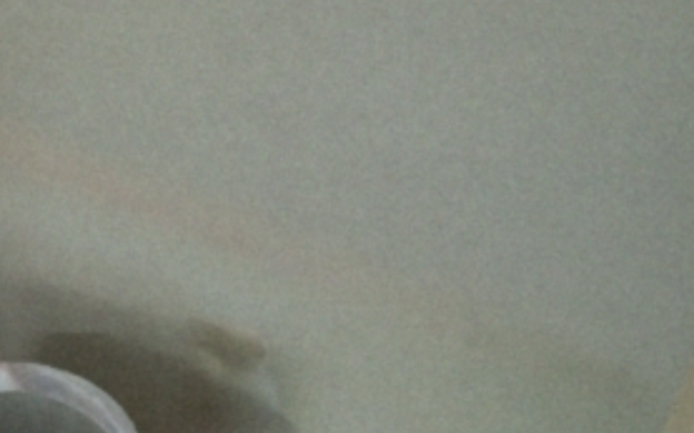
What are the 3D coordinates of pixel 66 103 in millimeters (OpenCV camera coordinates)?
(-239, -96, 3797)

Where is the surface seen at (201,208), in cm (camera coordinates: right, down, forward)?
(-12.5, -0.6, 383.3)

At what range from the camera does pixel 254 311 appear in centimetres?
390.1

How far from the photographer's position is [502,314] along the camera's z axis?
3.807 meters

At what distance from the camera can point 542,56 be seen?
359.2 centimetres

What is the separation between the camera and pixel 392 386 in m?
3.912

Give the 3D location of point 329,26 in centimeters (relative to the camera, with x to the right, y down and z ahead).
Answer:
(-1.4, -15.6, 364.1)

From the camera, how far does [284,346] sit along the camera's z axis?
3919 millimetres

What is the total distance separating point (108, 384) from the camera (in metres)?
4.025

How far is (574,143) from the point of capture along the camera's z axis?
3.646 metres

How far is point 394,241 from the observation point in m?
3.788

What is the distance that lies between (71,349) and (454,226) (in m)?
0.439

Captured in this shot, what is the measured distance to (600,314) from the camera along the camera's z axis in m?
3.771
